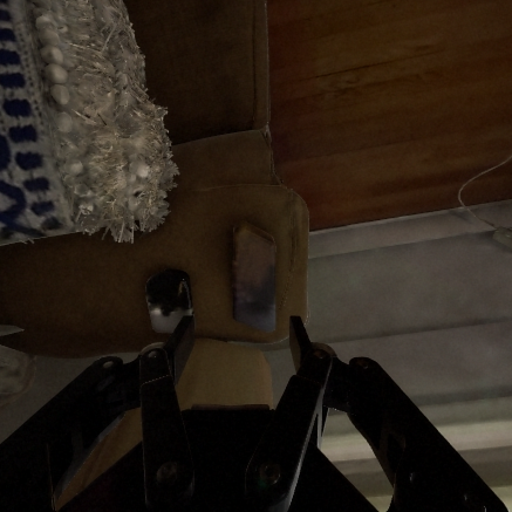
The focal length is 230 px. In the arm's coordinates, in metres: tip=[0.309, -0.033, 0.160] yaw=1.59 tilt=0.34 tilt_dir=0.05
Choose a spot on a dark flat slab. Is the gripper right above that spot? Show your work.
Dark flat slab: at (247, 259)
Where the gripper would land: (245, 263)
Gap right in the image ~ 0.003 m
Gap up in the image ~ 0.005 m
Image right, in the arm's axes = (cos(yaw), sin(yaw)) = (cos(1.59), sin(1.59)) = (-0.019, 1.000)
Image up, in the arm's axes = (-sin(yaw), cos(yaw)) = (-1.000, -0.019)
Move = gap right * image right + gap up * image up = 0.003 * (-0.019, 1.000) + 0.005 * (-1.000, -0.019) = (-0.005, 0.003) m
New position = tip + move = (0.309, -0.033) + (-0.005, 0.003) = (0.304, -0.030) m
Length of the move = sqrt((-0.005)**2 + 0.003**2) = 0.006 m
Lined up (within 0.02 m)? 0.006 < 0.02, so yes
